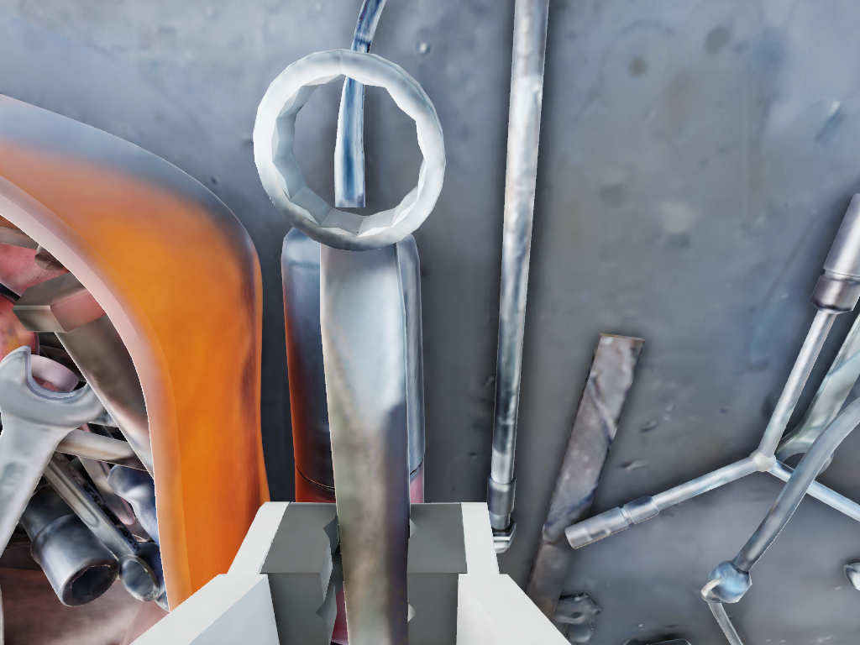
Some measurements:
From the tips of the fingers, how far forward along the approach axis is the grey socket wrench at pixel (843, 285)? about 4.6 inches
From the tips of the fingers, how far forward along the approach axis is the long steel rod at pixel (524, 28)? about 4.8 inches
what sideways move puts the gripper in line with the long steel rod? right by 1.8 inches
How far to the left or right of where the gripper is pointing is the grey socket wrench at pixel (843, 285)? right by 7.6 inches
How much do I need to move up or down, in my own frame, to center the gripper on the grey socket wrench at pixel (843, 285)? up by 0.7 inches
